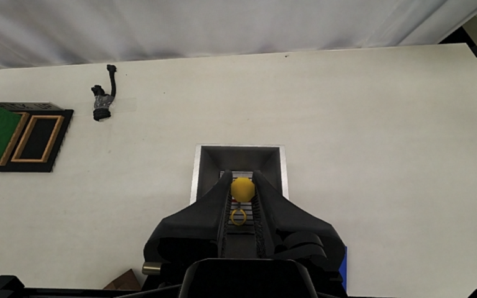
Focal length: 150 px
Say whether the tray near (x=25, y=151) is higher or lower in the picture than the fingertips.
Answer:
Higher
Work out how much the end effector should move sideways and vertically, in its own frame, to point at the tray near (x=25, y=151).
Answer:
38.1 cm left, 3.7 cm down
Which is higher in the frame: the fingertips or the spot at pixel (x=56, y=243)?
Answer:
The fingertips
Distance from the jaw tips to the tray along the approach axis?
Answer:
About 14.0 cm
